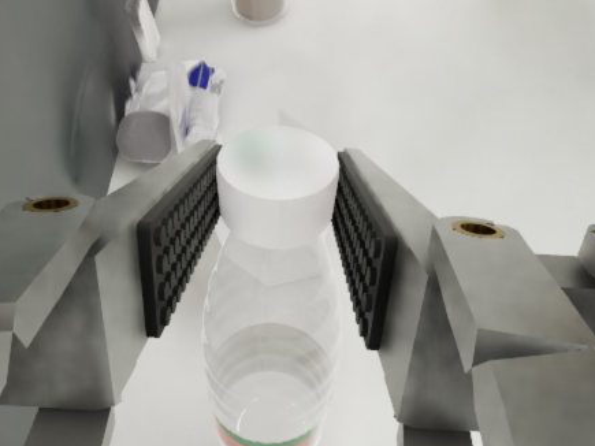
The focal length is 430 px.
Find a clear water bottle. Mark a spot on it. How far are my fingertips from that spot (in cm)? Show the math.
Where the fingertips would meet: pixel (278, 180), depth ≈ 13.2 cm
Clear water bottle: pixel (293, 290), depth ≈ 13.2 cm
Forward = object depth - fingertip depth = 13.2 - 13.2 = 0.0 cm
Right of the fingertips ≈ 0.5 cm
Down from the fingertips ≈ 3.3 cm
Straight-line distance = sqrt(forward^2 + right^2 + down^2) = sqrt(0.0^2 + 0.5^2 + 3.3^2) = 3.3 cm
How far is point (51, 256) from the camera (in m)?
0.04
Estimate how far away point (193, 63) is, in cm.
46.2
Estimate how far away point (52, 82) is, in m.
0.34
